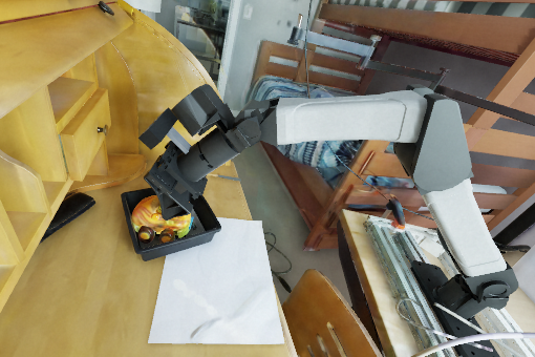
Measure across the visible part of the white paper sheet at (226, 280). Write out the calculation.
Real size ≈ 21.6 cm
Opposite edges: (161, 280), (272, 281)
Apparent size = √((272 − 161)² + (281 − 280)²) = 111 px
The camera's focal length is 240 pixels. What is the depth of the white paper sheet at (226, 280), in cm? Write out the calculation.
Distance from the camera = focal length × real size ÷ apparent size = 240 × 21.6 ÷ 111 = 46.7 cm
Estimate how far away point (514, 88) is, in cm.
111.2
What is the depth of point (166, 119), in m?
0.403
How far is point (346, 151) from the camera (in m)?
1.468
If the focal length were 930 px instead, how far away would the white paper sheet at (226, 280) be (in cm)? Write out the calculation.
Distance from the camera = focal length × real size ÷ apparent size = 930 × 21.6 ÷ 111 = 181.0 cm
